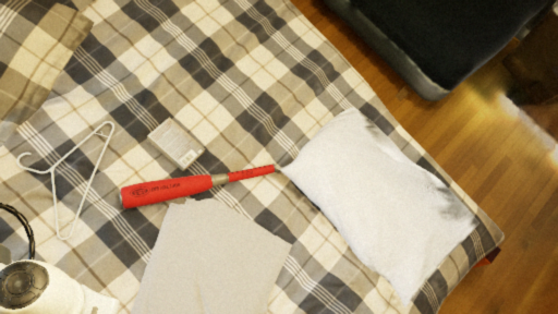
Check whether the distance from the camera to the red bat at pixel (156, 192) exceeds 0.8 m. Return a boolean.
True
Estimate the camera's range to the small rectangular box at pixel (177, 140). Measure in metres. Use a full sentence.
The small rectangular box at pixel (177, 140) has a depth from the camera of 1.67 m.
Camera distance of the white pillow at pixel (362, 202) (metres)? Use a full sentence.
In this image, the depth of the white pillow at pixel (362, 202) is roughly 1.64 m.
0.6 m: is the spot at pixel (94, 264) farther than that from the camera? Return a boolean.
True
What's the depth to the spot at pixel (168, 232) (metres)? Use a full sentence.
The spot at pixel (168, 232) has a depth from the camera of 1.56 m.
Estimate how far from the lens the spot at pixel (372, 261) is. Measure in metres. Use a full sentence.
From the lens, the spot at pixel (372, 261) is about 1.64 m away.
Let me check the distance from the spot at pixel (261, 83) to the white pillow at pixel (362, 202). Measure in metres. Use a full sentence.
Measured in 3D, the distance from the spot at pixel (261, 83) to the white pillow at pixel (362, 202) is 0.59 m.
